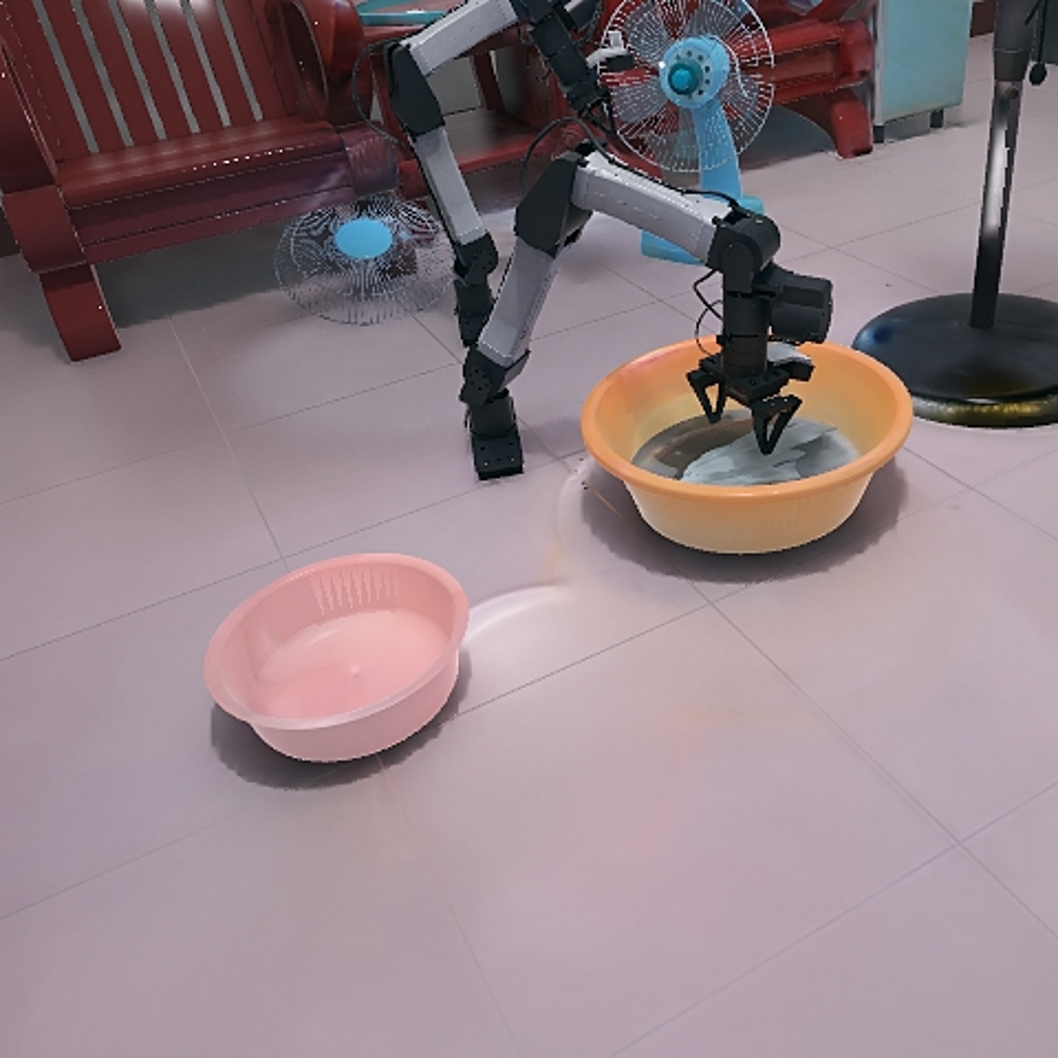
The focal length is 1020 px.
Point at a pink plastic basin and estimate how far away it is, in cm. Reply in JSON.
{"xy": [353, 635], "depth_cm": 118.3}
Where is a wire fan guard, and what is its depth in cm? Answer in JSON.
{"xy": [353, 243], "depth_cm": 196.3}
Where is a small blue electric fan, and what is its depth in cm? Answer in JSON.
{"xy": [699, 91], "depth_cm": 197.2}
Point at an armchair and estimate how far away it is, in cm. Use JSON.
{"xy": [56, 186], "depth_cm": 182.2}
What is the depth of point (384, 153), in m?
2.006
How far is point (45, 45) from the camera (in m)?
2.099
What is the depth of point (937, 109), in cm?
263.3
